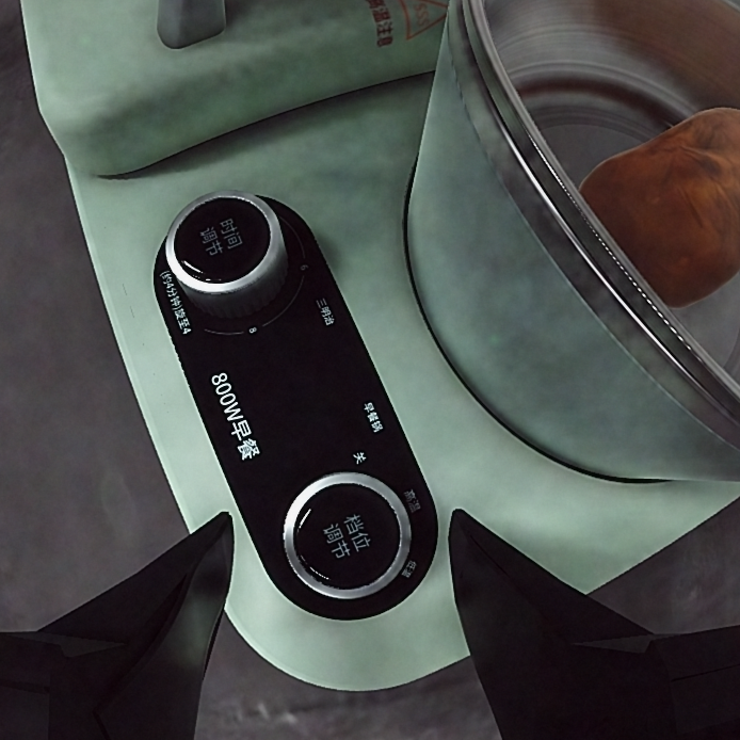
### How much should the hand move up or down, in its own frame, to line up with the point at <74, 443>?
13 millimeters down

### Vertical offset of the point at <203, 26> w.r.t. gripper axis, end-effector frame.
133 millimeters up

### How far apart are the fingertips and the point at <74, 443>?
137 millimeters

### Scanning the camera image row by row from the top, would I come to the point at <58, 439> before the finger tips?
yes

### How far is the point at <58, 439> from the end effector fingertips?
144 millimeters

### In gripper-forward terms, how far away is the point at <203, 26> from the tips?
55 millimeters

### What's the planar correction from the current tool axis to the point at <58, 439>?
118 millimeters left; 12 millimeters down

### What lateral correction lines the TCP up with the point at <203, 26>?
39 millimeters left

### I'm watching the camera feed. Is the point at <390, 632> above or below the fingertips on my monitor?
below

